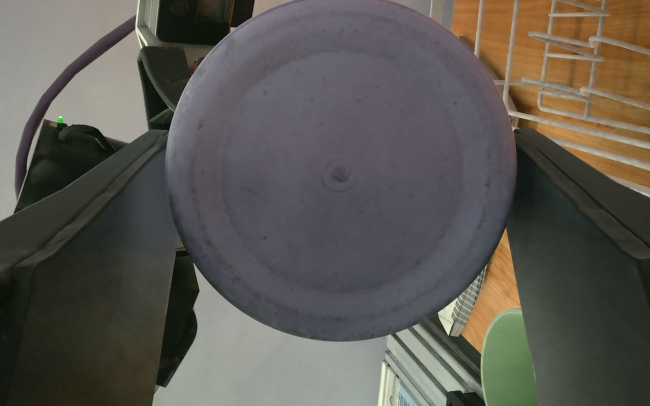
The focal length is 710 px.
The white dish rack at pixel column 555, row 86 sits 44.4 cm from the camera.
Looking at the purple cup at pixel column 411, row 142 and the surface at column 325, row 351, what sits nearer the lens is the purple cup at pixel column 411, row 142.
Going straight from the surface at column 187, row 273 to the surface at column 325, row 351 covers 49.5 cm.
Ranking the surface at column 572, row 194 and the surface at column 187, row 273 by depth, the farther comes out as the surface at column 187, row 273.
The distance between the camera and the surface at column 236, row 198 comes out to 12.2 cm.
The surface at column 546, row 190 lies at roughly 11.7 cm from the camera.
From the viewpoint of this photo, the surface at column 260, row 207 is 12.3 cm away.
From the viewpoint of this photo, the surface at column 69, row 397 is 9.4 cm away.
